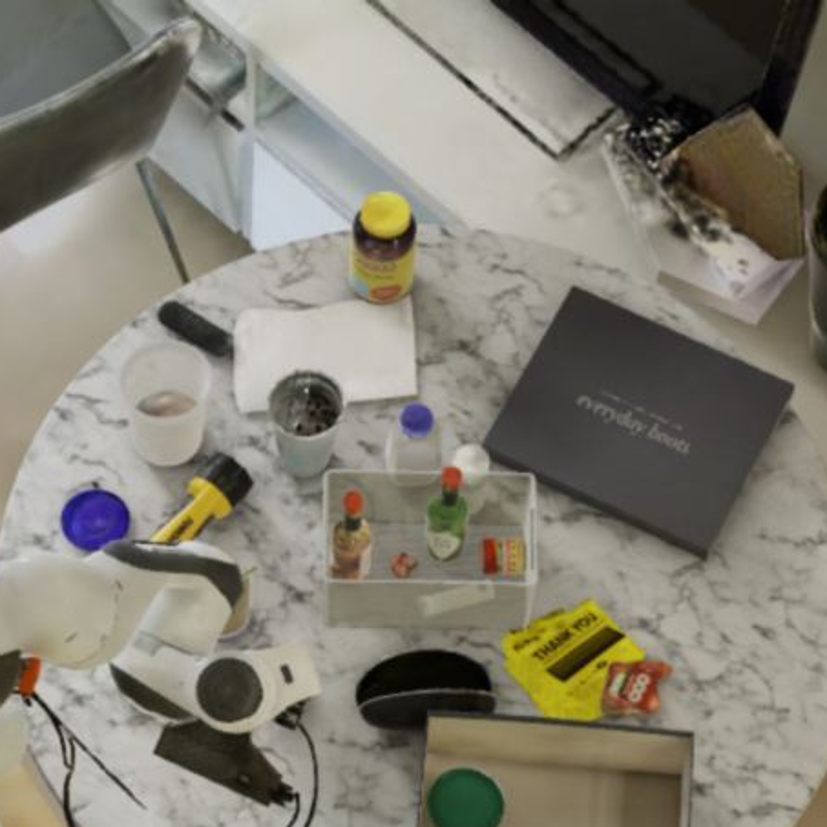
Quick check: width of the dark grey box lid seen at column 667, row 475 in metres? No need to be exact.
0.3 m.
Please compare the chair seen at column 13, row 99 and the open black case seen at column 437, row 687 and say which is nearer to the camera.
The open black case.
